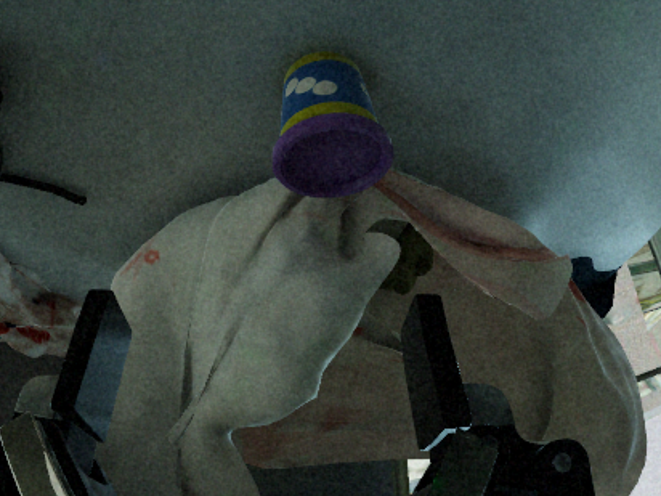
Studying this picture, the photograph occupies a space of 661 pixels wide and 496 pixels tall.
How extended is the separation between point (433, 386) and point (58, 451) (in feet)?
0.273

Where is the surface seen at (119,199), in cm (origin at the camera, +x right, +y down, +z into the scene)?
(-14.8, -3.2, 26.8)

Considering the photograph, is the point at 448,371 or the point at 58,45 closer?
the point at 448,371

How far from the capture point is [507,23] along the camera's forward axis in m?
0.169

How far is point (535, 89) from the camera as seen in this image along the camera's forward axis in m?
0.209

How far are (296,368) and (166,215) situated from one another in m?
0.188

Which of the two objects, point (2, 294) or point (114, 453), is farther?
point (2, 294)

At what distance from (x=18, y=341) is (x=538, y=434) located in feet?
1.887

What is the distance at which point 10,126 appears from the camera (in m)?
0.188

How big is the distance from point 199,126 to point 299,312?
11.9cm

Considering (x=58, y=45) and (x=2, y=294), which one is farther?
(x=2, y=294)

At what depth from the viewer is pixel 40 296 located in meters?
0.408

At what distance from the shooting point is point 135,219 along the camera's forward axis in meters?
0.292

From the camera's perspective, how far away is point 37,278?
0.376 m

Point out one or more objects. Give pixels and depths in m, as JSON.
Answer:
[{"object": "blue yellow container", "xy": [344, 92], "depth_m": 0.165}]

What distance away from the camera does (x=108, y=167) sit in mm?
235

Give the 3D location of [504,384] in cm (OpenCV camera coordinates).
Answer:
(16.2, 12.8, 35.6)

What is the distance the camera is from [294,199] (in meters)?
0.219
